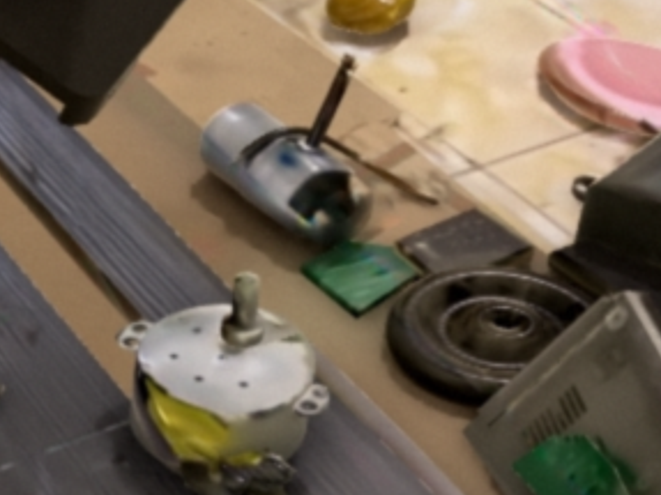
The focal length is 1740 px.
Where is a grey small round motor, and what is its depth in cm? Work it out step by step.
Location: (247, 369)
Edge pixels: (140, 444), (315, 364)
Apparent size = √((315 − 140)² + (444 − 364)²) = 192 px
Actual size ≈ 5.2 cm
Depth = focal length × actual size ÷ apparent size = 1740 × 5.2 ÷ 192 = 47.1 cm
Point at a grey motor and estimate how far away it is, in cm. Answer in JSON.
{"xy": [318, 203], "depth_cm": 94.4}
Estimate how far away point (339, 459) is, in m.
0.470
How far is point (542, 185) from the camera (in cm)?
102.7
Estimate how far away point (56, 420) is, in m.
0.484
